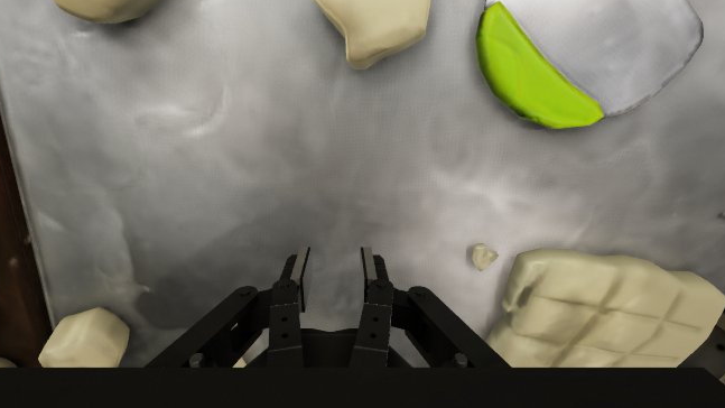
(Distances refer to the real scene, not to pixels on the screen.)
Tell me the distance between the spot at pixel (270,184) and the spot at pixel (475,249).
approx. 18.7 cm
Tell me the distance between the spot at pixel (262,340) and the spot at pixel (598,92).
approx. 36.5 cm
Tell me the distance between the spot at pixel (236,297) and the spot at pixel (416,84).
approx. 18.6 cm
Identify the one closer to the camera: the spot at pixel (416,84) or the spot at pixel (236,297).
the spot at pixel (236,297)
